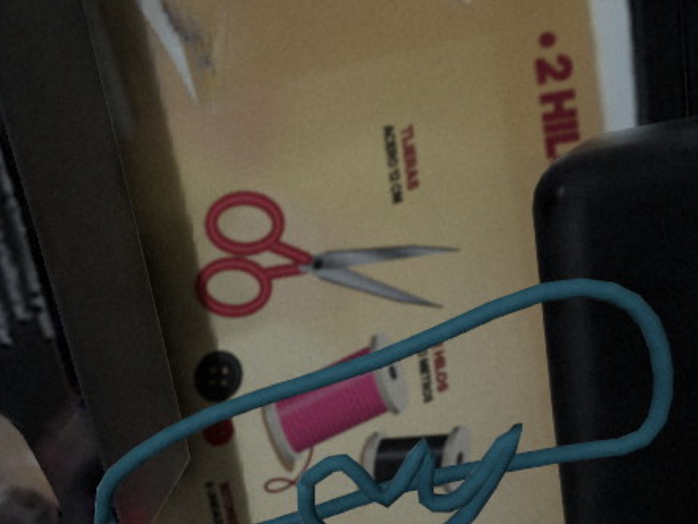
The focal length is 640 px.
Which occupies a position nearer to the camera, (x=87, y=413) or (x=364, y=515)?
(x=87, y=413)

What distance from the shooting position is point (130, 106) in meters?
0.224

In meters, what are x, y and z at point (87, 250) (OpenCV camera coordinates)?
(-0.078, -0.003, 0.197)

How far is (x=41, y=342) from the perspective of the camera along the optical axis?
0.600 feet

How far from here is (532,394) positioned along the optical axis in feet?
0.777

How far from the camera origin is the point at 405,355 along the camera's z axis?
84mm

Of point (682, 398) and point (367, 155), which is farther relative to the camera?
point (367, 155)

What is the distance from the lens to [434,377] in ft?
0.783

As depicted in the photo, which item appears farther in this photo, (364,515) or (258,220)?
(364,515)

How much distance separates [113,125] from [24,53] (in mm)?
48

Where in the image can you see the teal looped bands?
(499, 463)

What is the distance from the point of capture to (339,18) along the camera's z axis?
21.1cm

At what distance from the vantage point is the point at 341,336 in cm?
23.8

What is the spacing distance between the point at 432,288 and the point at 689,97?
0.105m

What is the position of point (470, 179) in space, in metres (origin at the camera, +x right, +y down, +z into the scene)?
(0.042, -0.028, 0.219)

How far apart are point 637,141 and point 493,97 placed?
97 mm

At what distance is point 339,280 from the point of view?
0.233 m

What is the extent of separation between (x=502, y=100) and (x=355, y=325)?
9.3 centimetres
